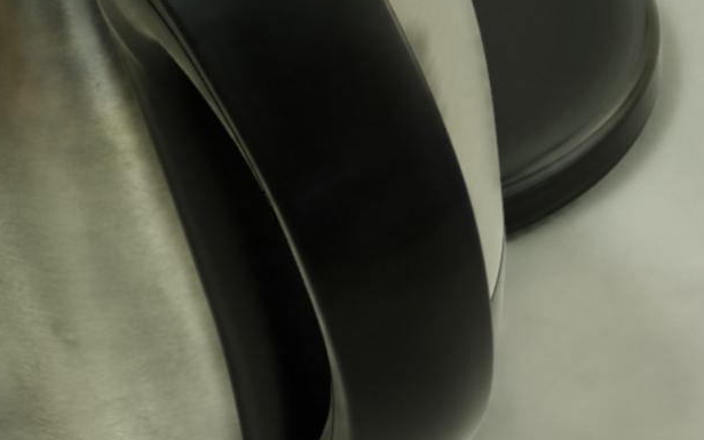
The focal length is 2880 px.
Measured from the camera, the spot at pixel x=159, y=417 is 23.5 inches away.
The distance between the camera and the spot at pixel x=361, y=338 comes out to 19.5 inches.
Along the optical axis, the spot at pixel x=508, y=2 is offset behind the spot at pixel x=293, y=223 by 11.4 inches.
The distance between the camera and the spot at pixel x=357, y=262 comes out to 19.2 inches.
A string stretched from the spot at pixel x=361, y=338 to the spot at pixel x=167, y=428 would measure 4.5 inches.
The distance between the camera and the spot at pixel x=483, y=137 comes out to 24.6 inches.
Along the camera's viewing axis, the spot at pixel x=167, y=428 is 23.6 inches out.
